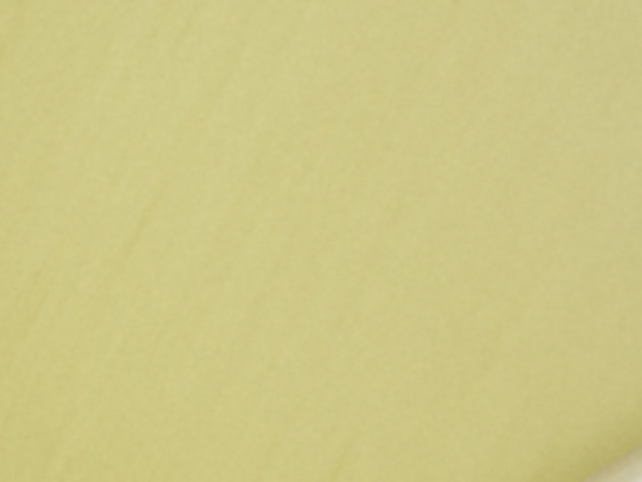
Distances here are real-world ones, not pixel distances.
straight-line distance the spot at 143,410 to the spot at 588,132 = 0.10 metres
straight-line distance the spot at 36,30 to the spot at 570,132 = 0.13 metres
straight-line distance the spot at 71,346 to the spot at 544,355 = 0.11 metres
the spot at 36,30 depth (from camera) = 0.34 metres
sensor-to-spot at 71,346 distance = 0.32 metres
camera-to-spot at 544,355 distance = 0.25 metres
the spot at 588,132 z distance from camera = 0.25 metres
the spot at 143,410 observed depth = 0.30 metres
